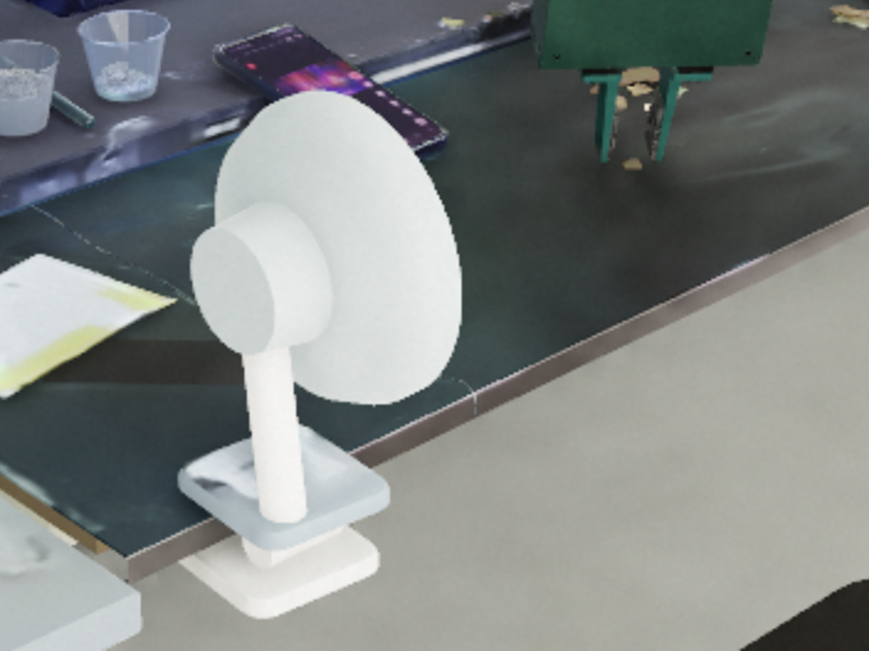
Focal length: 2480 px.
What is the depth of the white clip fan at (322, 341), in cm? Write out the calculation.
Physical size ≈ 26.6 cm
Endpoints: (307, 601), (337, 94)
Apparent size = √((337 - 307)² + (601 - 94)²) = 508 px
Depth = focal length × physical size / apparent size = 2480 × 26.6 / 508 = 129.9 cm
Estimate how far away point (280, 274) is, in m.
1.20
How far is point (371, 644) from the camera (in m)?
2.48
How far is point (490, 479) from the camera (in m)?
2.77
